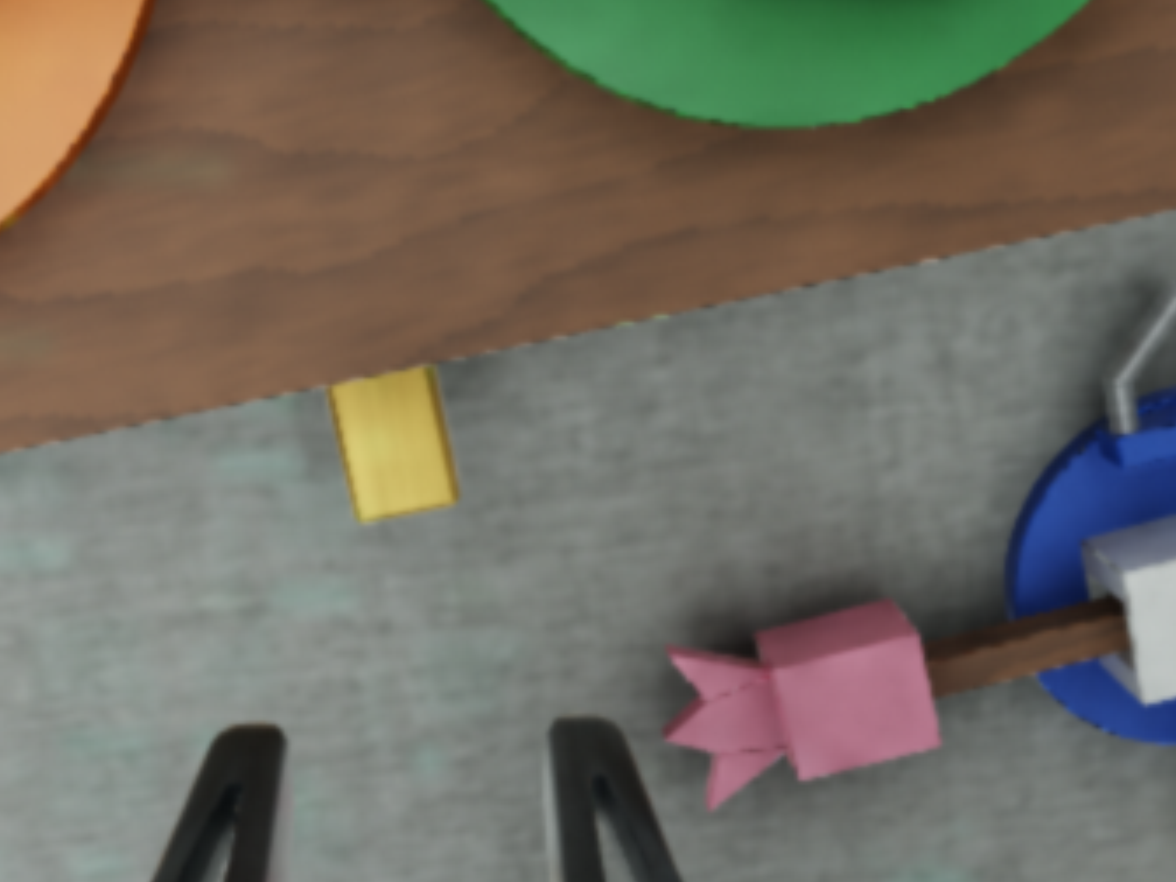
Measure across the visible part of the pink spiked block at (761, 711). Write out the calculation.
Real span ≈ 3.1 cm
Opposite edges: (661, 733), (926, 677)
Apparent span = √((926 − 661)² + (733 − 677)²) = 271 px
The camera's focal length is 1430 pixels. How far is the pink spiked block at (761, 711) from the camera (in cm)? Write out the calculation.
Depth = focal length × real span / apparent span = 1430 × 3.1 / 271 = 16.4 cm
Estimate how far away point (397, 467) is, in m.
0.127
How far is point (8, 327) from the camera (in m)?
0.102
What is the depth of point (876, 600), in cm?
17.5
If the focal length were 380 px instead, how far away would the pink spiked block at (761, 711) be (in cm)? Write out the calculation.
Depth = focal length × real span / apparent span = 380 × 3.1 / 271 = 4.3 cm
